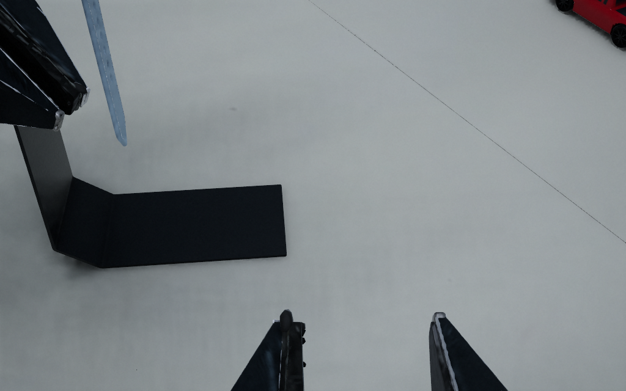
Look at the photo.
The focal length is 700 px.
What distance is the black stand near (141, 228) from the robot's fingertips in centimetres? Return JSON.
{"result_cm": 28}
sideways offset pixel (597, 259) vs gripper
[centimetres] Return JSON. Positive means right.
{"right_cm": 14}
Is pixel (281, 148) to the gripper's left or to its right? Return JSON.
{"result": "left"}
